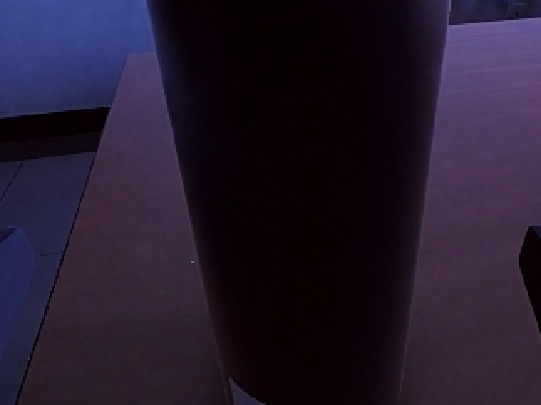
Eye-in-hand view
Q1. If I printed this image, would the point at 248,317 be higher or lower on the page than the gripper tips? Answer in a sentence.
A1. In the image, the point at 248,317 appears lower than the gripper tips.

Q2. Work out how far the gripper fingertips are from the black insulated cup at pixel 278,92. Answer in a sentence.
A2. Right now, the black insulated cup at pixel 278,92 is 2.9 centimeters from the gripper tips.

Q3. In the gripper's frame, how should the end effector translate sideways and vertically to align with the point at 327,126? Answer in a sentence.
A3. The alignment correction needed for the point at 327,126 in the gripper's frame is 0.8 centimeters right and 2.1 centimeters up.

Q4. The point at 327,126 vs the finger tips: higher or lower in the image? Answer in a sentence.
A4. In the image, the point at 327,126 appears higher than the finger tips.

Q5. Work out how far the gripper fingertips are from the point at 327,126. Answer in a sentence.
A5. Right now, the point at 327,126 is 2.5 centimeters from the gripper tips.

